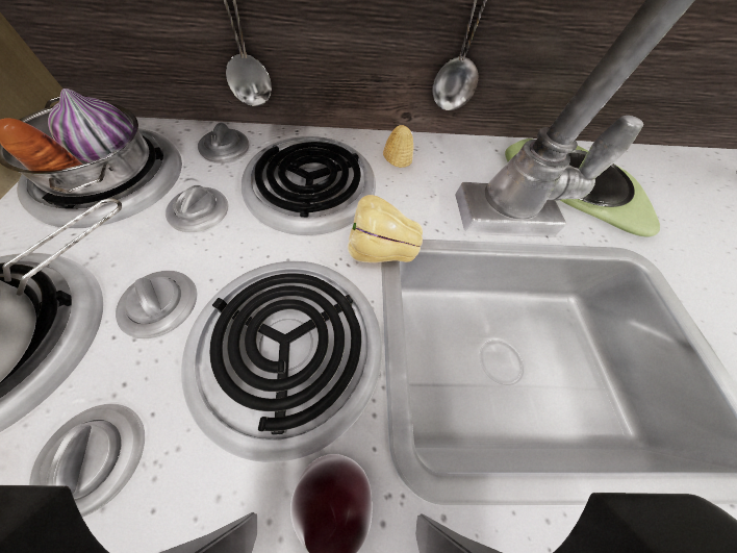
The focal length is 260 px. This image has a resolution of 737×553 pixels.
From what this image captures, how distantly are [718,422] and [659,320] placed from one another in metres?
0.075

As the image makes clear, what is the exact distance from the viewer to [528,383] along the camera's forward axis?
0.860 ft

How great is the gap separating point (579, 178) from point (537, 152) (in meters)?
0.051

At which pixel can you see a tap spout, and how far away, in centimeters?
[630, 41], 15.1 centimeters

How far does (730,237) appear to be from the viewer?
28.5 cm

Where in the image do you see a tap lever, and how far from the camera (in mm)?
(610,150), 206 mm

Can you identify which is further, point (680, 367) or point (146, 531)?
point (680, 367)

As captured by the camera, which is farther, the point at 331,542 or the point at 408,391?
the point at 408,391

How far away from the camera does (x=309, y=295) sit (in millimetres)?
188

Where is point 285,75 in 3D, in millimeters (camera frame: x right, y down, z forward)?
(-87, -211, 266)

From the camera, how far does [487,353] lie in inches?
10.73

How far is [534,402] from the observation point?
255 mm

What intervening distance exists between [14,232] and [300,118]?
282 millimetres

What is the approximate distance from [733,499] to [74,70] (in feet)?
2.047

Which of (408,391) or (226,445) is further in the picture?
(408,391)

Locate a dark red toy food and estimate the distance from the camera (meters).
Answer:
(321, 498), 0.121 meters

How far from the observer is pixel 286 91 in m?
0.279

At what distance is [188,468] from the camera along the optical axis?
0.150 metres

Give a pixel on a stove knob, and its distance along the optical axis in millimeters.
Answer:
(90,459), 138 millimeters

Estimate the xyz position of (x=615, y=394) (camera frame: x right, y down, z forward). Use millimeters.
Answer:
(231, 109, 264)

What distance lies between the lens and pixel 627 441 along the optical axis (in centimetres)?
24.6
